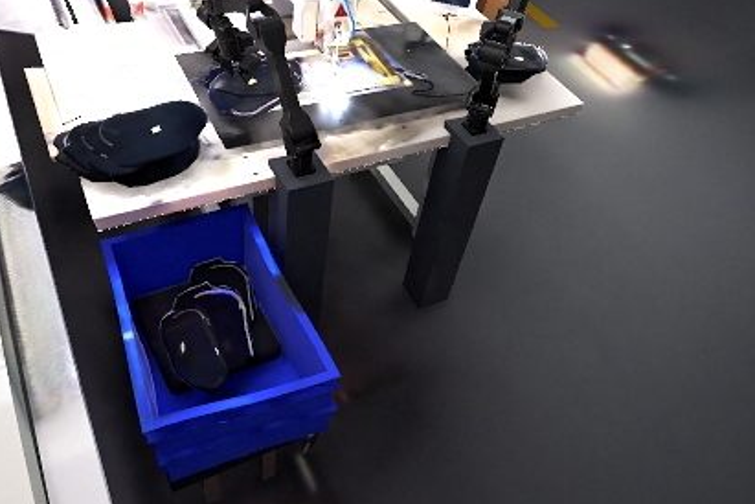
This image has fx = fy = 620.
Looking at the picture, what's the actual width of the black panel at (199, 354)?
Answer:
0.14 metres.
